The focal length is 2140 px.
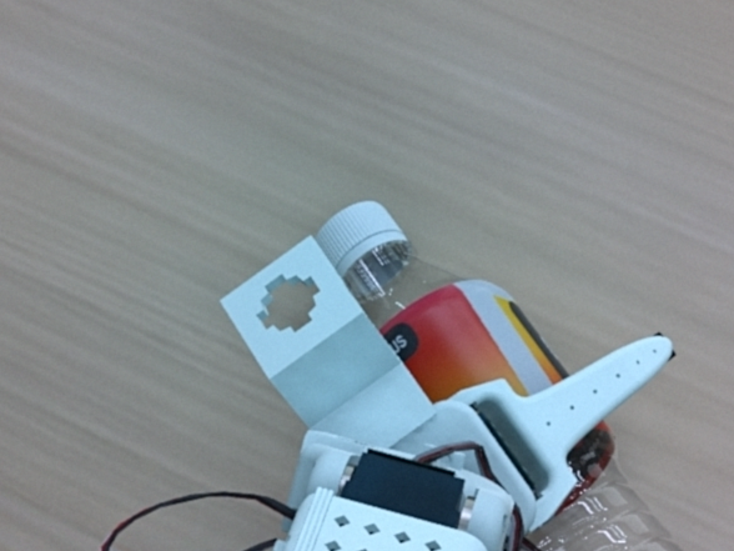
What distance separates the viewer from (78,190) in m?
0.845

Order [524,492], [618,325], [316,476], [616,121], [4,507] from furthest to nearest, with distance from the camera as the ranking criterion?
1. [616,121]
2. [618,325]
3. [4,507]
4. [524,492]
5. [316,476]

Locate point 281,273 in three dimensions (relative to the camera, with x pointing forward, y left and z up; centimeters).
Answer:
(65.8, 2.6, 0.1)

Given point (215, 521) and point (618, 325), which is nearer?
point (215, 521)

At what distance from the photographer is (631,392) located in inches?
26.92

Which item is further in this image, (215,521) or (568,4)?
(568,4)

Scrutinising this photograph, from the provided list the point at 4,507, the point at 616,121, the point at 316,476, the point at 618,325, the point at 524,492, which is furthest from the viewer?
the point at 616,121

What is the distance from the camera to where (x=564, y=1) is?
90.9cm

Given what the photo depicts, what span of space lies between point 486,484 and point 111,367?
0.223 meters

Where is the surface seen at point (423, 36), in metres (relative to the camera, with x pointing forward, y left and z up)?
(0.895, -0.024, 0.100)

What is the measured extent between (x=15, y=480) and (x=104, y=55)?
19.9 cm

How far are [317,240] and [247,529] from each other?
0.109 metres

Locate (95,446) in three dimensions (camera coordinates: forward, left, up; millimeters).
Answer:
(782, 99, -62)

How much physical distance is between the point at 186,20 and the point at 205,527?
0.236 m

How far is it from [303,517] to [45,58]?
37.4 centimetres

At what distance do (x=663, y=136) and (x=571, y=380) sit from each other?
21.9 cm

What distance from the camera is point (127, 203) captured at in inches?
33.18

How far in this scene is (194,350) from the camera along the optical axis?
2.646 ft

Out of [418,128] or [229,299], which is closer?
[229,299]

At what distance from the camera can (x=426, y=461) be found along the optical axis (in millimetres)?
612

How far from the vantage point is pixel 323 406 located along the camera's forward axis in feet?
2.144

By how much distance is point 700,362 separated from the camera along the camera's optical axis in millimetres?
812

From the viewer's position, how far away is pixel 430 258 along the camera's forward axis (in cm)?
83.4
